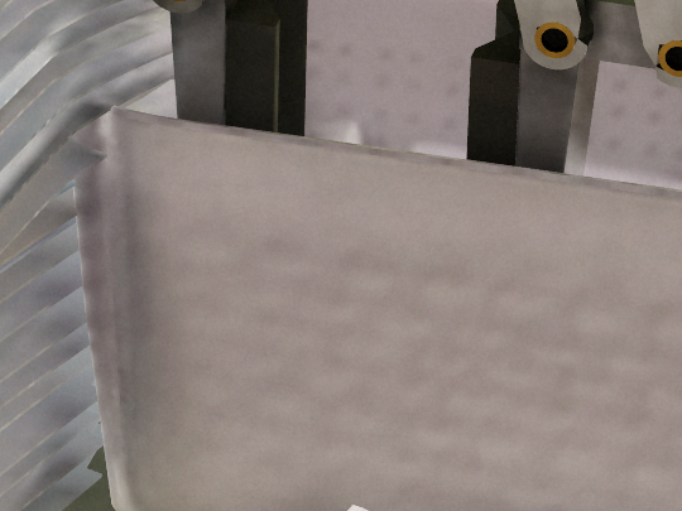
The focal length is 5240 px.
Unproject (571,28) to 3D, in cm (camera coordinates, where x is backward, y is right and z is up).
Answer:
(-76.0, 3.3, 3.3)

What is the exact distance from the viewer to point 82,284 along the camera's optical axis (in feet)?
2.57

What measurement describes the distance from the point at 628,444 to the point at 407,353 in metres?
0.04

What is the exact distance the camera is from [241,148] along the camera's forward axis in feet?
2.50

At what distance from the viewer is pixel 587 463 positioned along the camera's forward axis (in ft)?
2.53

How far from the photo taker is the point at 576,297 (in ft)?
2.50

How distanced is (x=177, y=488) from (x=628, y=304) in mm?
73

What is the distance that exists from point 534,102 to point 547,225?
0.02 meters

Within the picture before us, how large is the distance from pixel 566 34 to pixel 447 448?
0.210 ft

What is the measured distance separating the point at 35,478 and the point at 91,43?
0.216 ft

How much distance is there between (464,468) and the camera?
30.44 inches

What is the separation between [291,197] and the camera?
764mm

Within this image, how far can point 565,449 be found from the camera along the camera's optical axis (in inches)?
30.32

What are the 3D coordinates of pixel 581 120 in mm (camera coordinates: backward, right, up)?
(-786, 36, 20)

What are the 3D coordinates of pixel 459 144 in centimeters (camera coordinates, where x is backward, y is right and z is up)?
(-88.9, 2.0, 1.9)

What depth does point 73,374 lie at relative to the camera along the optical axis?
0.79 metres

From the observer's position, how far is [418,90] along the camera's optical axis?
0.89m
